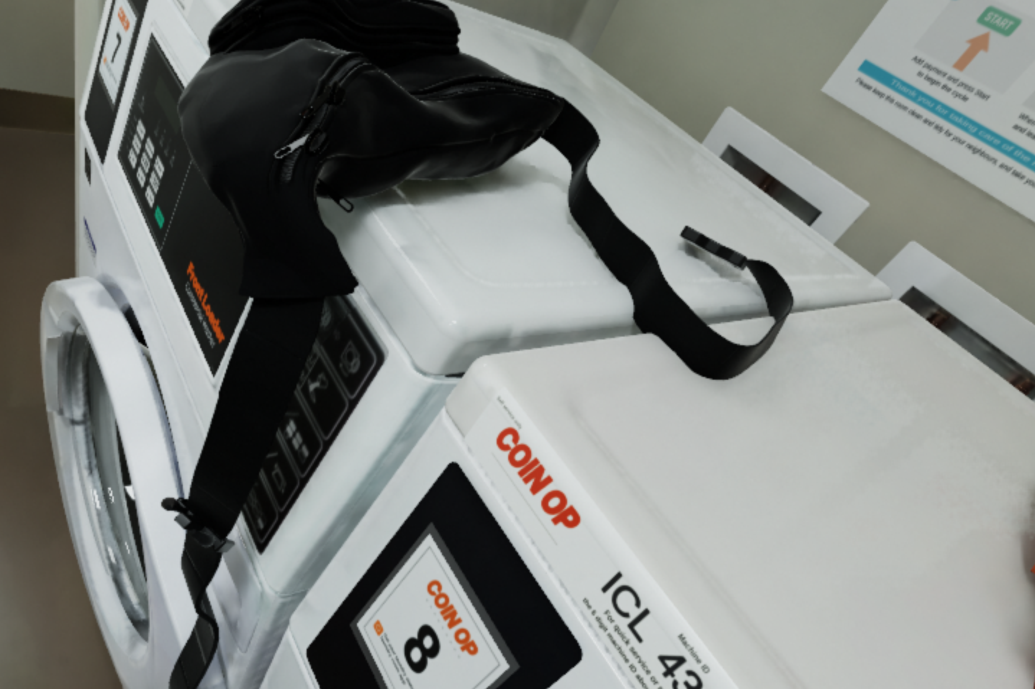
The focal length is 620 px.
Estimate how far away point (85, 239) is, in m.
0.826
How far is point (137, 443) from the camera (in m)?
0.583
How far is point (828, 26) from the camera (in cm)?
85.6
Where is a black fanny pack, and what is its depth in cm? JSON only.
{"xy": [328, 97], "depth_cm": 30.1}
